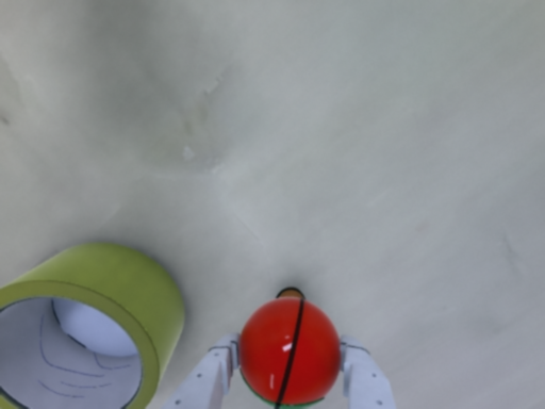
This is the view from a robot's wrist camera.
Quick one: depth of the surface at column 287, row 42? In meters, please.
Estimated at 0.141m.
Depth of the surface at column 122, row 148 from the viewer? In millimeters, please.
I'd estimate 154mm.
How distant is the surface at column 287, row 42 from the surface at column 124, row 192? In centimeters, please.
12.7cm
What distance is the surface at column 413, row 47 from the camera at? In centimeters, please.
Looks like 14.2cm.
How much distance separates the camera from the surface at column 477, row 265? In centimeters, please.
I'd estimate 17.8cm.
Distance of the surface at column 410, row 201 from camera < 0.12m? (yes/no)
no
